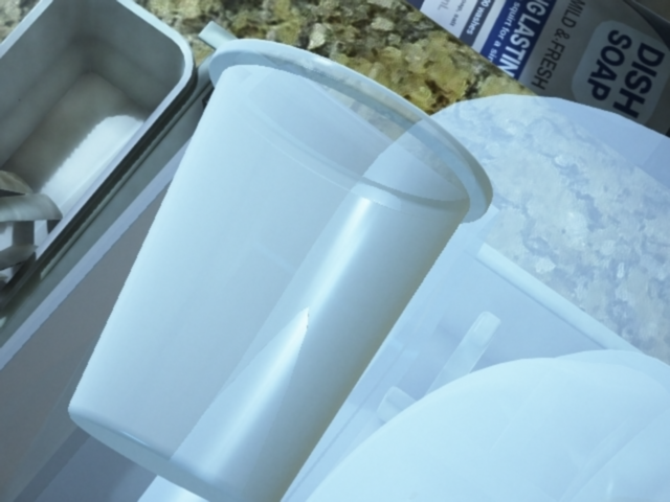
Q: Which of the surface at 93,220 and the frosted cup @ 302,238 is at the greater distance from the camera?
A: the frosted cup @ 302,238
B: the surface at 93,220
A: B: the surface at 93,220
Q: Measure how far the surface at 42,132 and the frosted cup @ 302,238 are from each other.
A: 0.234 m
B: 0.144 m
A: A: 0.234 m
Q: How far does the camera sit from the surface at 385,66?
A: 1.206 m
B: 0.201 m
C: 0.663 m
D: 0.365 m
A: C: 0.663 m
